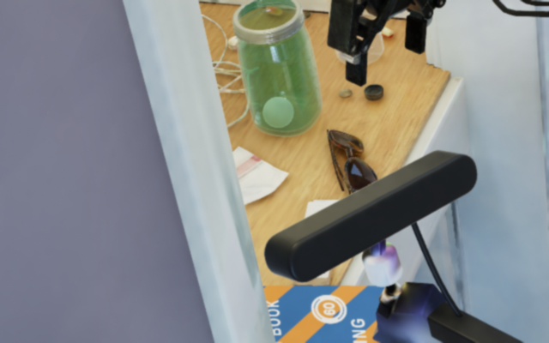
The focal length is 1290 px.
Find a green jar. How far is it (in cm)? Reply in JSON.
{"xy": [271, 55], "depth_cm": 157.8}
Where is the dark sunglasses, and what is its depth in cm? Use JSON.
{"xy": [354, 175], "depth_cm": 156.3}
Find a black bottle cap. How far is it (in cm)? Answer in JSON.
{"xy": [371, 90], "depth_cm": 170.7}
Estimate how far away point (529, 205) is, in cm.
181.8
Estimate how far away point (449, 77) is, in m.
1.72
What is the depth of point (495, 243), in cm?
189.6
